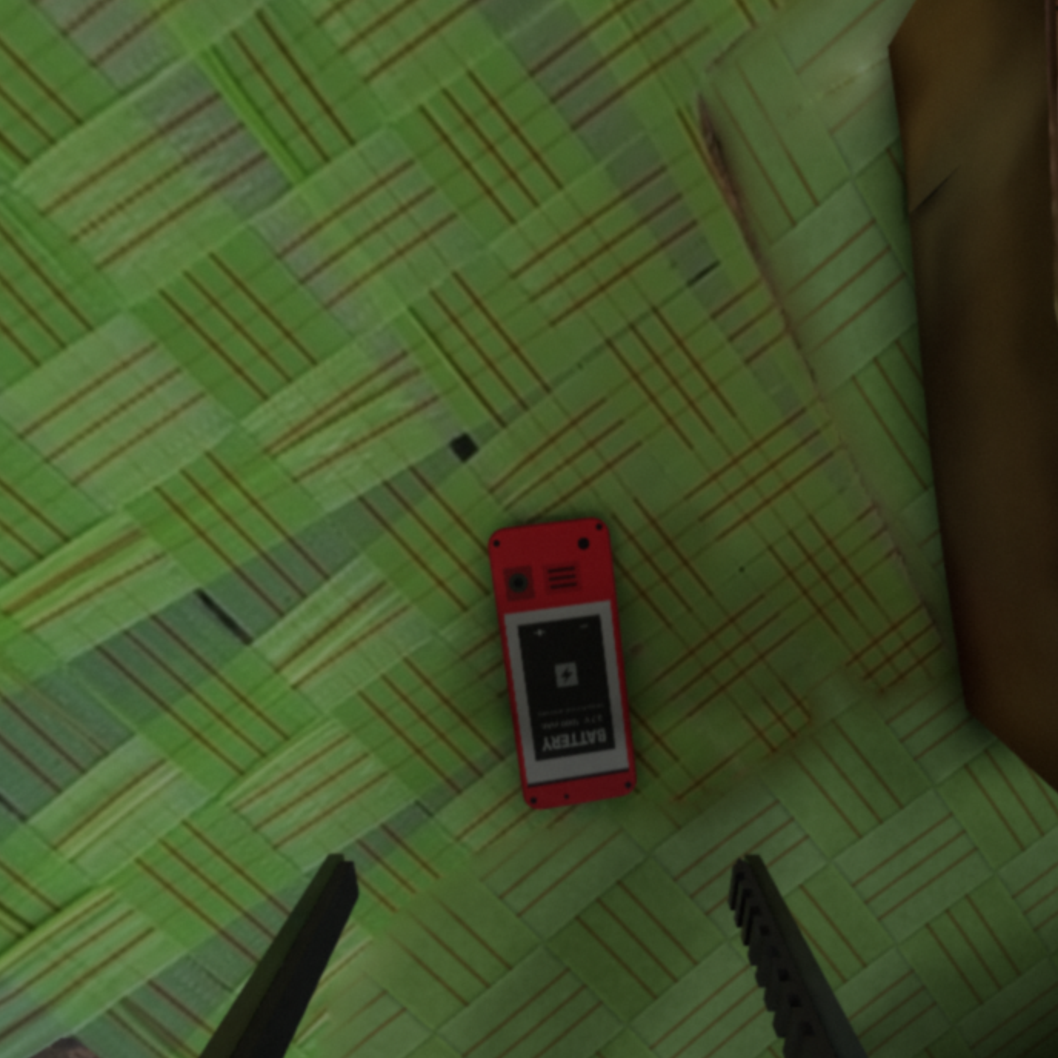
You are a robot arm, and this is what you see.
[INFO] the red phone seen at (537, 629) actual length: 0.111 m.
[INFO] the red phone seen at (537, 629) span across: 0.045 m.
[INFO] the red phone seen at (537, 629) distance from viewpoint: 0.164 m.
